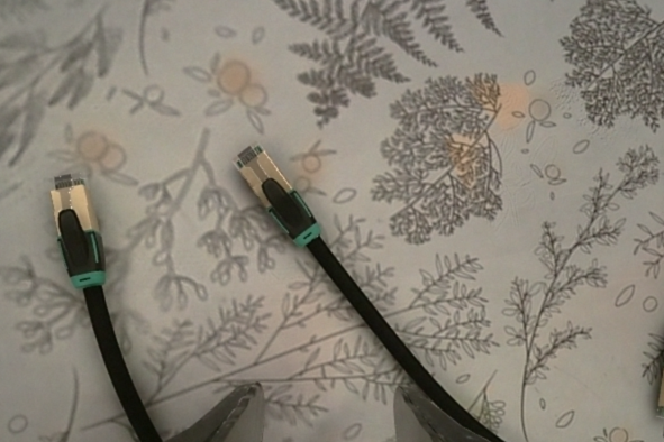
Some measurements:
Ignoring left-right and up-down, how far ahead of the fingers along the approach axis is the black cable plug seen at <80, 228>? Answer: Roughly 0.054 m.
How much more forward travel do the fingers need to be level with point <461, 235>? Answer: Something like 0.072 m.
lateral offset of the black cable plug seen at <80, 228> from the gripper fingers? Answer: 0.082 m left, approximately.
Left of the end effector or right of it, where's point <461, 235>? Answer: My answer: right.
